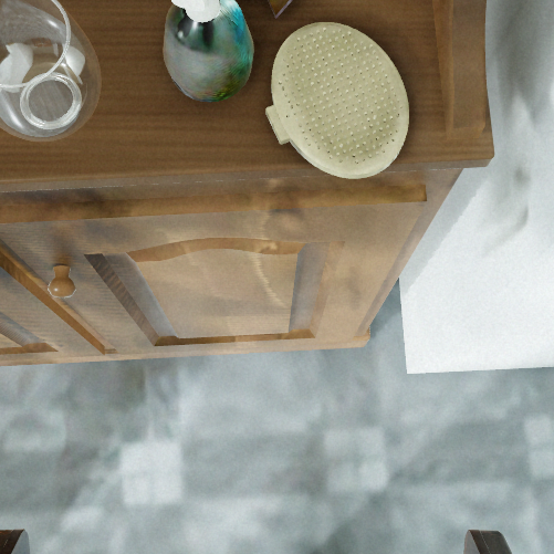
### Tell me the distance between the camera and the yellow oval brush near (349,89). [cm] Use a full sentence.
Looking through the camera, the yellow oval brush near (349,89) is about 60.4 centimetres away.

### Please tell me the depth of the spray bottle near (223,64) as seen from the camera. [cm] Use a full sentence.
The camera depth at the spray bottle near (223,64) is 57.3 centimetres.

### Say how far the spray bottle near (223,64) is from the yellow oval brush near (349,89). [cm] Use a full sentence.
A string stretched from the spray bottle near (223,64) to the yellow oval brush near (349,89) would measure 9.3 centimetres.

